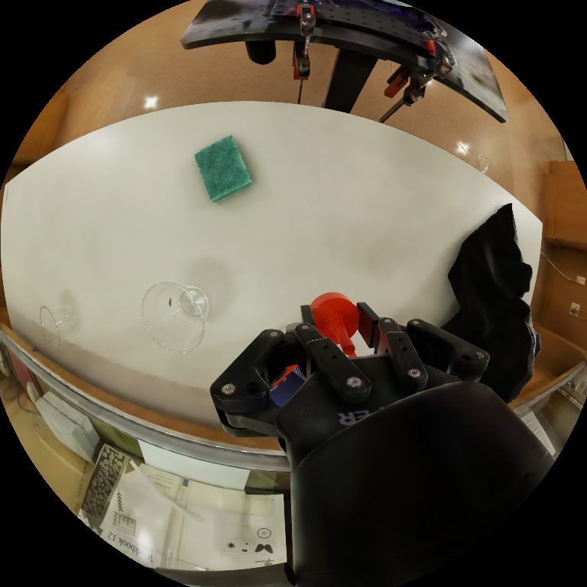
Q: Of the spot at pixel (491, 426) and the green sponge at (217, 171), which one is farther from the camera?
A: The green sponge at (217, 171)
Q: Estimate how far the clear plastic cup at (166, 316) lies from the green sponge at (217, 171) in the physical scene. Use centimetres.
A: Around 21.7 cm
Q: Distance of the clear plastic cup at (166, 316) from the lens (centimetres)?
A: Around 27.5 cm
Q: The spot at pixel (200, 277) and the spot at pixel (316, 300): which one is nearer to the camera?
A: The spot at pixel (316, 300)
